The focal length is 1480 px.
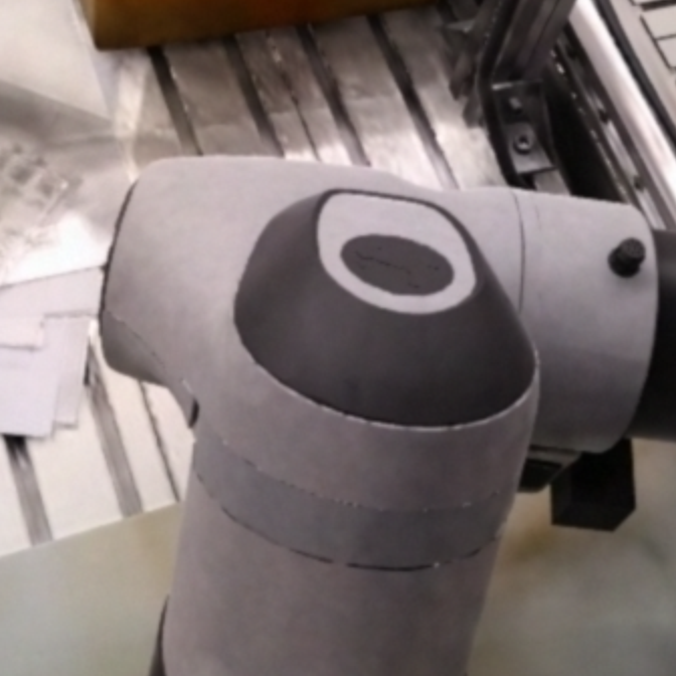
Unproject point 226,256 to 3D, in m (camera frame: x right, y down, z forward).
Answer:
(-0.033, -0.024, 0.442)

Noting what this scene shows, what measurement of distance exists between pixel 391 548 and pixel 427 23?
454 mm

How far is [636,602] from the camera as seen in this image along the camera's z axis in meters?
0.655

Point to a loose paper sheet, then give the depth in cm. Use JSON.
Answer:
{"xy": [79, 332], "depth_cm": 67.1}

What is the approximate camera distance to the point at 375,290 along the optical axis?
0.396 m

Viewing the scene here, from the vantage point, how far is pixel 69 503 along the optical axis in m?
0.635

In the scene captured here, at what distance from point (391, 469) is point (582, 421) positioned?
12.8 cm

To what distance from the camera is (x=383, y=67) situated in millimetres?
771

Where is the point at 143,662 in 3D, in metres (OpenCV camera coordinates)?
(-0.079, 0.132, 0.608)

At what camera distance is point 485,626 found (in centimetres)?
63.9

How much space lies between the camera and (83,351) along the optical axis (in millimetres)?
667

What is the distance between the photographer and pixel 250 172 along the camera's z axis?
0.483m

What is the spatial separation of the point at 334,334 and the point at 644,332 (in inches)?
5.44

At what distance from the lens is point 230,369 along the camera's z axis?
400 mm
